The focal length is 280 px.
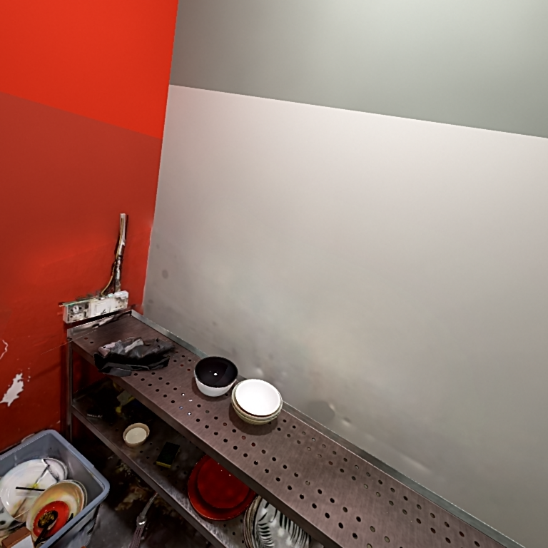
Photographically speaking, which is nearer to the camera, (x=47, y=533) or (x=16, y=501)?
(x=47, y=533)

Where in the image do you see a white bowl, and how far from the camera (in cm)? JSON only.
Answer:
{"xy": [260, 404], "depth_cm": 96.0}

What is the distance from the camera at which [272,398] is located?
968 millimetres

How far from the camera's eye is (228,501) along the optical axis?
956 mm

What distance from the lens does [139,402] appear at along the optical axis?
4.073 feet

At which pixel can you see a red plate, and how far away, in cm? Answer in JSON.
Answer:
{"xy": [198, 504], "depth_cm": 92.2}

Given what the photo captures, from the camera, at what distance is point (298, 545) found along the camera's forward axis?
865 millimetres

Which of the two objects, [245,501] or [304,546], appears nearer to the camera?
[304,546]

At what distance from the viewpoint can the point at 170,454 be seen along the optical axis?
1.059 meters

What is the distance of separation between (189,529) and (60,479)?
576mm

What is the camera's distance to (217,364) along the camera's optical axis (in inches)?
41.93

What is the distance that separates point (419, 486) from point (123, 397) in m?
1.165

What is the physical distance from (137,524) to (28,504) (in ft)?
1.383

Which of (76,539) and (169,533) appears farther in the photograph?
(169,533)

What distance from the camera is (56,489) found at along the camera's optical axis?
1.055 meters

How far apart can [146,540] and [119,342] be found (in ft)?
2.823

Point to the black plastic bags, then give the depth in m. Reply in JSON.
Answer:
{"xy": [128, 359], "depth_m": 1.036}

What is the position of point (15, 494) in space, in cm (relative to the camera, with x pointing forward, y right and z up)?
(106.0, -96.8, -82.7)

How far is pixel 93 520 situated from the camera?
1.063 m

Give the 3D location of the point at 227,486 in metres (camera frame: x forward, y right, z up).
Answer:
(1.008, -0.164, -0.756)

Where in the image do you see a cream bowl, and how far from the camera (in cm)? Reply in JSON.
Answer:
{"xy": [56, 490], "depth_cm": 105.6}
